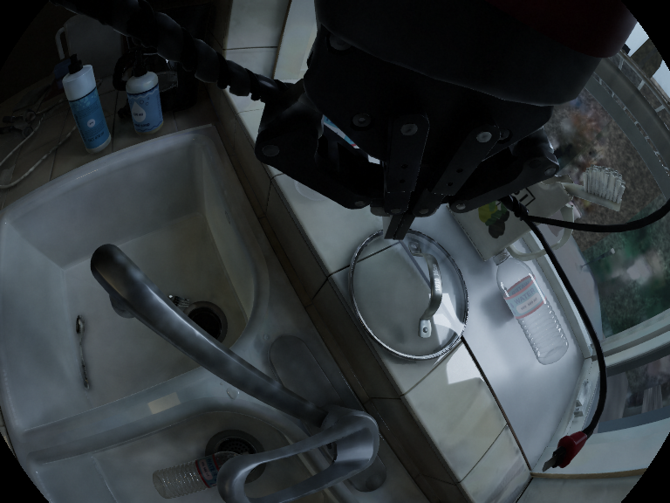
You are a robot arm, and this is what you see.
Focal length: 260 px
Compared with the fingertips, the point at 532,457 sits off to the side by 0.264 m right.
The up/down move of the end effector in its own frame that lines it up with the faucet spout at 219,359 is 0.091 m down.
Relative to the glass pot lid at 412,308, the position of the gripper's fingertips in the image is higher.
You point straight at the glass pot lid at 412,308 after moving 0.045 m right and 0.041 m down.
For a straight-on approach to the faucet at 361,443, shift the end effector 0.016 m left and 0.163 m down.
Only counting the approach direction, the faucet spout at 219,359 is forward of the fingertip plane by 0.028 m.
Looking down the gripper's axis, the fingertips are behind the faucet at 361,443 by 0.064 m.
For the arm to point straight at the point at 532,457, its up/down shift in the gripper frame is 0.295 m down.
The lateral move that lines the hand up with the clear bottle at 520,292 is 0.223 m right.
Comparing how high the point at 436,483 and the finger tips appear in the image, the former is lower.
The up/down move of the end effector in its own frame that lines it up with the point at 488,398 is 0.167 m down.
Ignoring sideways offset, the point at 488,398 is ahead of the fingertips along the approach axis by 0.168 m.
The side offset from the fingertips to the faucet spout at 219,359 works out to 0.120 m left.
